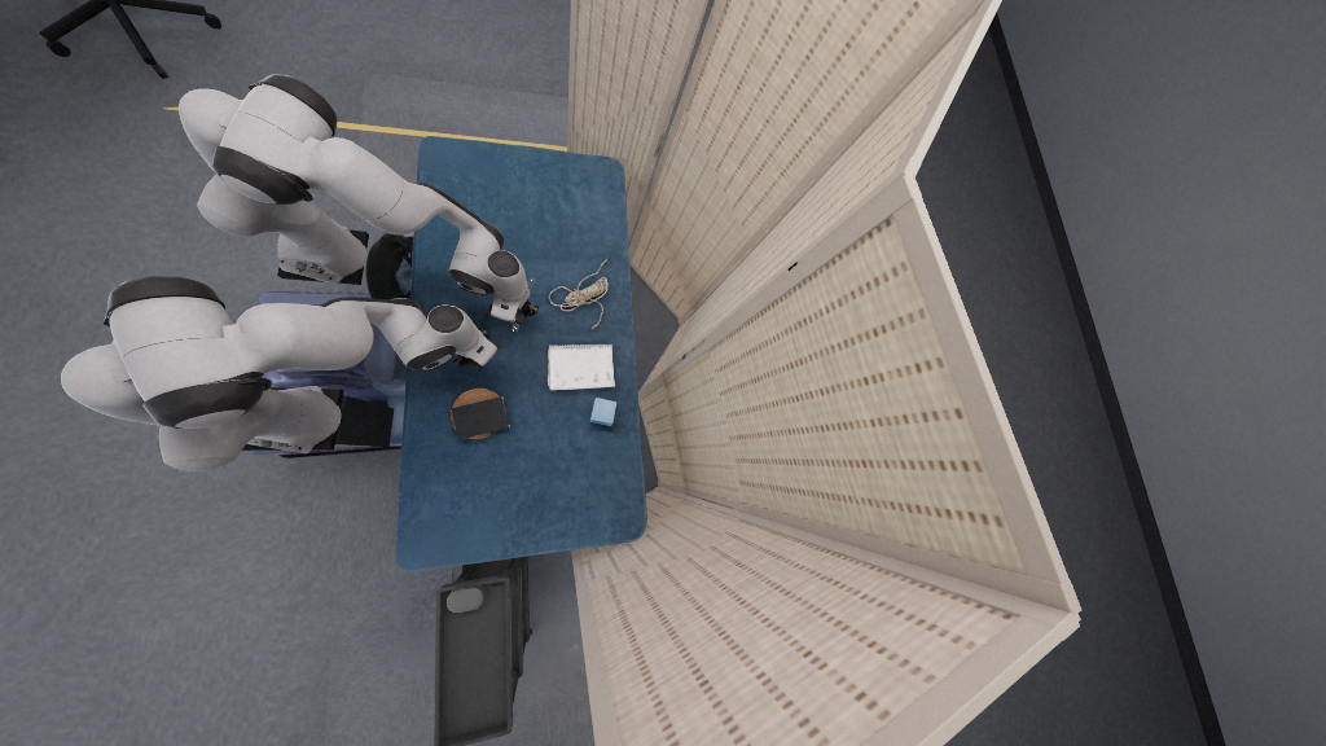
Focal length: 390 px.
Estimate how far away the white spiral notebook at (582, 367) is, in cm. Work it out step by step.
Real size ≈ 21.1 cm
Edge pixels: (548, 367), (612, 367)
Apparent size = 612 − 548 = 64 px
Depth = focal length × real size ÷ apparent size = 390 × 21.1 ÷ 64 = 128.6 cm
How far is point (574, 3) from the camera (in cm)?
125.0
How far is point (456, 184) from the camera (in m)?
1.34
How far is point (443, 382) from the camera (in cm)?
120.2
